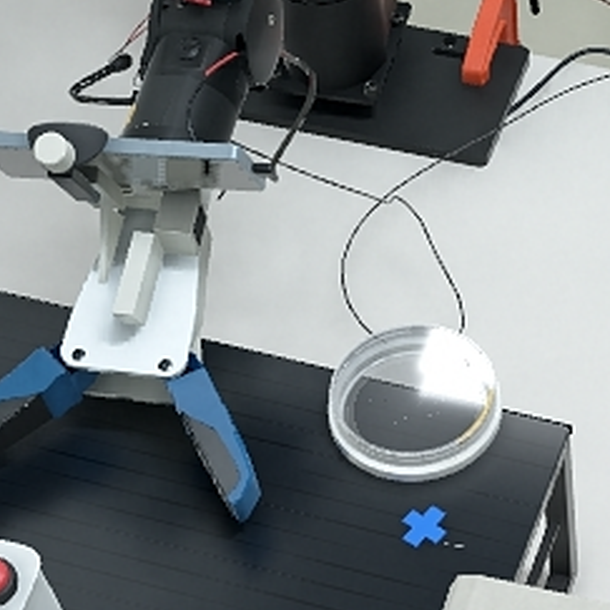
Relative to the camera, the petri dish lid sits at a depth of 131 cm.
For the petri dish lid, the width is 9 cm.
